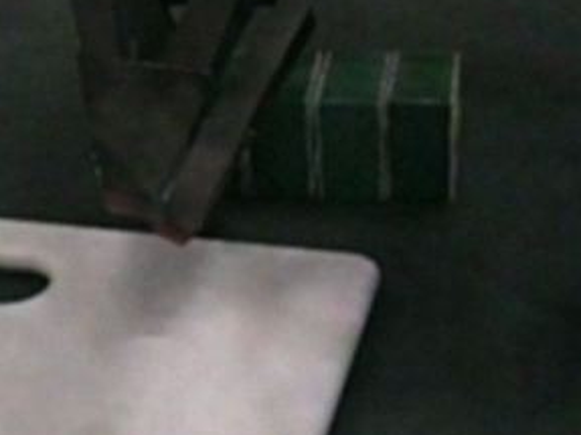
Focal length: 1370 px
How far back from the lens is the green sushi slice at (353, 110) in centimeters? Answer in JSON. -> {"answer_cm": 43.0}
Which is closer to the camera if you compare the surface at (488, 304) and the surface at (53, 96)? Answer in JSON. -> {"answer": "surface at (488, 304)"}
Which object has the greater depth, the surface at (446, 239) or the surface at (424, 395)? Answer in JSON. -> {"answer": "surface at (446, 239)"}
For the log: distance between the green sushi slice at (353, 110) and the surface at (339, 371) in centimeters? Answer in JSON. -> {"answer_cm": 9.9}
Depth-wise, how much farther is the surface at (3, 88) than the surface at (116, 363) in centimeters? Answer in JSON. -> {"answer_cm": 16.3}
